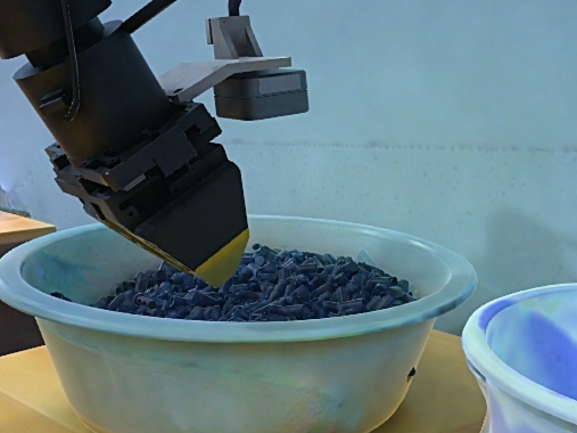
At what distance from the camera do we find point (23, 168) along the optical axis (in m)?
1.07

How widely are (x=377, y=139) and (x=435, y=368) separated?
0.21m

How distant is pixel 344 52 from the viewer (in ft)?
2.19

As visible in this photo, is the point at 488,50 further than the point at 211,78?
Yes

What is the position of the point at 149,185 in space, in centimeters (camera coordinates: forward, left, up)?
(38.3, 6.7, 1.6)

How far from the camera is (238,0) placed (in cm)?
43.7

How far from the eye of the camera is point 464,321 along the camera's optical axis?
0.61 m

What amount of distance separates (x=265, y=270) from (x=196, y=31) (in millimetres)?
346

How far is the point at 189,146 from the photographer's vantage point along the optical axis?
365 mm

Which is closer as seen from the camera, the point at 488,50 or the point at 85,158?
the point at 85,158

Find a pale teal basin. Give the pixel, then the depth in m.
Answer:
[159,381], 0.385 m

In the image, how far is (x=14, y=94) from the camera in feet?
3.51

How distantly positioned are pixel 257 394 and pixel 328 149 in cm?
34.7

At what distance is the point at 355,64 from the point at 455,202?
0.15 meters

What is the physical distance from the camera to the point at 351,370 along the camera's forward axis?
395mm

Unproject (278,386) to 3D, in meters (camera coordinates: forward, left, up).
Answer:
(0.384, 0.004, -0.084)

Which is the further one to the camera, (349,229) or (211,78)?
(349,229)

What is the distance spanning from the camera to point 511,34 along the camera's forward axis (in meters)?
0.56
